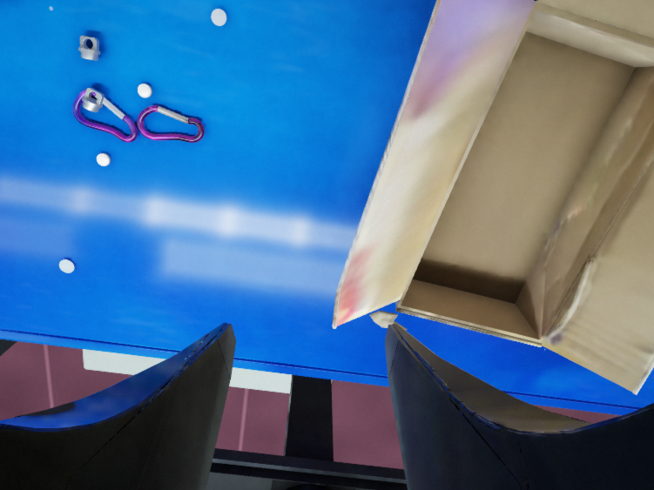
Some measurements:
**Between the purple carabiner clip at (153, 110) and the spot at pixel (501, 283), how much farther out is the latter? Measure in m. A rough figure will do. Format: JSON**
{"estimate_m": 0.05}

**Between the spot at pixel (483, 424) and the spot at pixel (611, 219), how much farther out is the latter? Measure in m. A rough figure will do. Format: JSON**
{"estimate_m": 0.20}

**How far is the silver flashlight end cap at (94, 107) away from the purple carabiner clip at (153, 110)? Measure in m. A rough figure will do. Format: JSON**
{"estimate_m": 0.04}

